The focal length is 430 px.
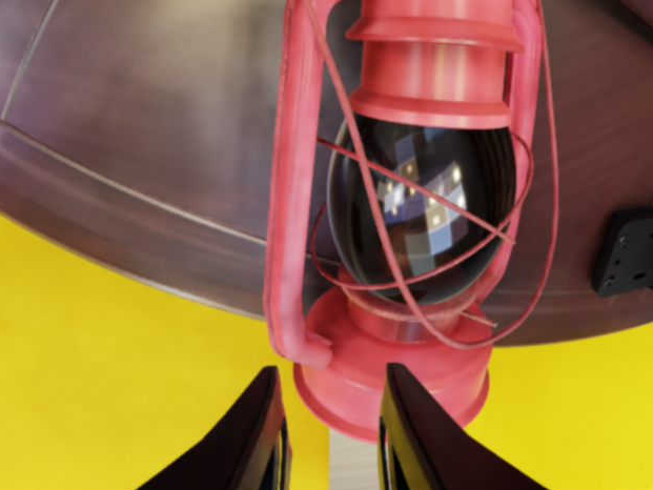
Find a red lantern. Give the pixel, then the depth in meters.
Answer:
(427, 93), 0.140 meters

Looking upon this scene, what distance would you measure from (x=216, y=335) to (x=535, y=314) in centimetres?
26.7

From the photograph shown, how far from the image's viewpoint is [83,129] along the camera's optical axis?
0.651 ft

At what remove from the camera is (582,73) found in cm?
20.8

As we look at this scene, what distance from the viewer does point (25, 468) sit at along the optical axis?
224mm

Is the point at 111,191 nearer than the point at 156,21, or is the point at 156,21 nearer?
the point at 156,21

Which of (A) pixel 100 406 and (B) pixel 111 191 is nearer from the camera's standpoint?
(B) pixel 111 191

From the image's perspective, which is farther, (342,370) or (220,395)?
(220,395)

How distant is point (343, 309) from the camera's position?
0.714ft

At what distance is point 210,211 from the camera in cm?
23.5

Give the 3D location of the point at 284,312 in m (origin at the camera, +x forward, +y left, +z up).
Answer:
(0.168, 0.016, -0.027)

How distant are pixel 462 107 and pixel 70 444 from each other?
31.9cm

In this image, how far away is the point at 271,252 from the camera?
161 millimetres

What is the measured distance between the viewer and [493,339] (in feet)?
0.516

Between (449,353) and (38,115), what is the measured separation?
9.55 inches

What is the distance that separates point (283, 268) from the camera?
0.523 ft

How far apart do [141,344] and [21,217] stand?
0.146m

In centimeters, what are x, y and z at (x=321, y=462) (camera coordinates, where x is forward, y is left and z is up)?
(31.5, 0.3, -17.2)
